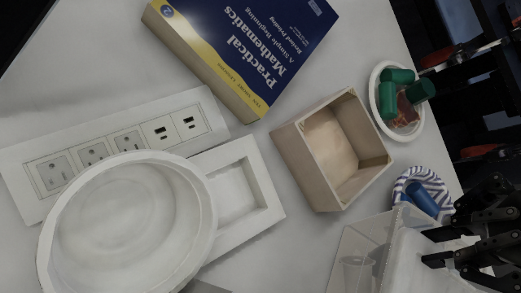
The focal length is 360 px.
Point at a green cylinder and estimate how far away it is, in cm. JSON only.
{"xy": [391, 110], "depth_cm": 59.6}
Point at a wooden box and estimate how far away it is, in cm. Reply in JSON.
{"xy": [337, 129], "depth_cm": 56.2}
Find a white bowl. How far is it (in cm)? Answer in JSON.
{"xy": [164, 228], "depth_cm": 37.6}
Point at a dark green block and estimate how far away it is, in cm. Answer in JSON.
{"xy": [420, 91], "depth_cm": 63.1}
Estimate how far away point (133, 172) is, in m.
0.343
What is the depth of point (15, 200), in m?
0.328
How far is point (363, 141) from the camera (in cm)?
54.7
